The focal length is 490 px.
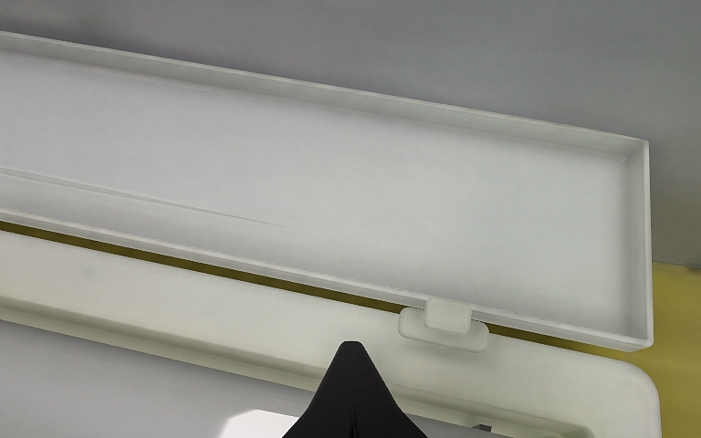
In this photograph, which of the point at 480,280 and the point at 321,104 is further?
the point at 321,104

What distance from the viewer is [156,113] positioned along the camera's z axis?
0.615 ft

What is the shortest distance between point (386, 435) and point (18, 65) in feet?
0.69

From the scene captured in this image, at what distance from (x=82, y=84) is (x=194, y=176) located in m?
0.07

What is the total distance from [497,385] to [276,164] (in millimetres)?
104

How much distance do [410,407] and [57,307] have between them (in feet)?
0.40

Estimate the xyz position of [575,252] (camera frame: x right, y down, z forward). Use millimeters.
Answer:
(75, 11, 162)

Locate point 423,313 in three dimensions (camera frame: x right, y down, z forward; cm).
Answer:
(2.2, 2.8, 14.7)

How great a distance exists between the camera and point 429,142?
180 mm

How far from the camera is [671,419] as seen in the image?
0.20 m

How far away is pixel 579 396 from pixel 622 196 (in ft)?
0.24

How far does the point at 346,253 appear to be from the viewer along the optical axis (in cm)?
16.3

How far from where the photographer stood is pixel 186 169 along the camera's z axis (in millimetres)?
177

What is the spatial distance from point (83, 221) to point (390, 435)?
0.14m

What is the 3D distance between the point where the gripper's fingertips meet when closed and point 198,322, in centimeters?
5.6

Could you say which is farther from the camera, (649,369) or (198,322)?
(649,369)

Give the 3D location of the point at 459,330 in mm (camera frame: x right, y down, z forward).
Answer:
(31, 32, 141)

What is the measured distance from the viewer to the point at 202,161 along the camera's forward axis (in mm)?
178

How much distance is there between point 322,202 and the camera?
171 mm

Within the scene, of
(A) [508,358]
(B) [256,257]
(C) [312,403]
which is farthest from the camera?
(B) [256,257]

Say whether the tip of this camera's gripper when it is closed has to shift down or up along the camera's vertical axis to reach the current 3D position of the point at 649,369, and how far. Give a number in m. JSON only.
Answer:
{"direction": "down", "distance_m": 0.032}

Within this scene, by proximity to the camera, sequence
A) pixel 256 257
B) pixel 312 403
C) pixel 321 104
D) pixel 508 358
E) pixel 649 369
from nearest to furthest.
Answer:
pixel 312 403, pixel 508 358, pixel 256 257, pixel 321 104, pixel 649 369

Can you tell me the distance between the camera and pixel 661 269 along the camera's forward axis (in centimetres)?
23.6

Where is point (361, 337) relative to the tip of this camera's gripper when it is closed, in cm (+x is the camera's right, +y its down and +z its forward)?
(0.3, 0.1, 3.0)

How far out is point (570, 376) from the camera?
0.461ft

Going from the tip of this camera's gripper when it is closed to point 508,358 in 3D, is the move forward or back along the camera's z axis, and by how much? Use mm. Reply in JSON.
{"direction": "forward", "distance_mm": 27}

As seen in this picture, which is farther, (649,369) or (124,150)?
(649,369)
